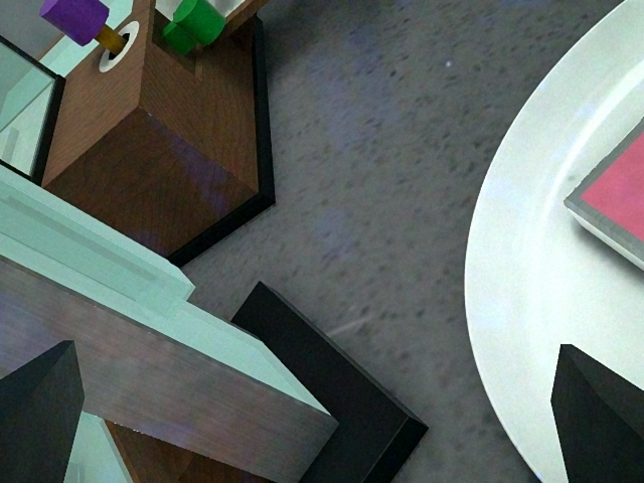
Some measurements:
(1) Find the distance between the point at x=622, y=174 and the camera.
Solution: 19.6 cm
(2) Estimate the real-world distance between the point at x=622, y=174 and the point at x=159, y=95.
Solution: 19.5 cm
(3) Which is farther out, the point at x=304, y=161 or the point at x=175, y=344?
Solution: the point at x=304, y=161
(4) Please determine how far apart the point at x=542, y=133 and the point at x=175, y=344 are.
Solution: 13.5 cm
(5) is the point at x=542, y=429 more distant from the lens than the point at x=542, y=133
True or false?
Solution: false
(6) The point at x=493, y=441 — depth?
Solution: 20.5 cm
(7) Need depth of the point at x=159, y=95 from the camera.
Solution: 30.7 cm
